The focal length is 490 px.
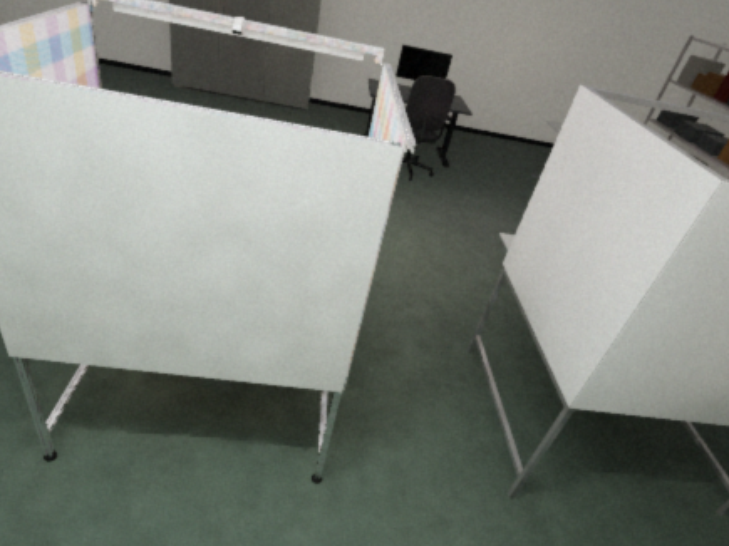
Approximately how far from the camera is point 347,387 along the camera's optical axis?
285.2 centimetres

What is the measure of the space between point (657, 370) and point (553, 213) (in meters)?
0.871

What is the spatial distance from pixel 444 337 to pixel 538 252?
1.101 meters

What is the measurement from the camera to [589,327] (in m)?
1.996

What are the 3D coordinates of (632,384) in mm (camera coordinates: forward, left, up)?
(1970, -1084, -452)

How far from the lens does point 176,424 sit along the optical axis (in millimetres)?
2433

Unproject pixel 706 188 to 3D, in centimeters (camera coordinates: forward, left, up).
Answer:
(151.8, -105.1, 26.0)

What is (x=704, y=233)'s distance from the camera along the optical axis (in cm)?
156.7

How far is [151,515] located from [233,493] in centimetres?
34.6

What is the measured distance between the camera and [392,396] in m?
2.867

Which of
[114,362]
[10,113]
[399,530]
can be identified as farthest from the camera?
[399,530]

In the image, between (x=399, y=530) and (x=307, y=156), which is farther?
(x=399, y=530)

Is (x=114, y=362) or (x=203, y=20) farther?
(x=203, y=20)

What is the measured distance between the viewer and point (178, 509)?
2.091m

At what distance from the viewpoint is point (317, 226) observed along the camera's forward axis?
1.511 m

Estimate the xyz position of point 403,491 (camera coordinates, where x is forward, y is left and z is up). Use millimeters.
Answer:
(2372, -188, -1076)

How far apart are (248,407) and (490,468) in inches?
52.44

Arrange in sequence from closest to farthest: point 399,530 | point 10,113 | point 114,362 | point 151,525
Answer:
point 10,113
point 114,362
point 151,525
point 399,530

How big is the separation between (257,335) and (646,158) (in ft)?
5.136

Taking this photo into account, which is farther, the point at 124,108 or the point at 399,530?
the point at 399,530

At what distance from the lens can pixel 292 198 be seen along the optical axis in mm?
1453

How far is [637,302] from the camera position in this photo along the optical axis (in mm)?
1738

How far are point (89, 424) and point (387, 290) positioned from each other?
2.139m
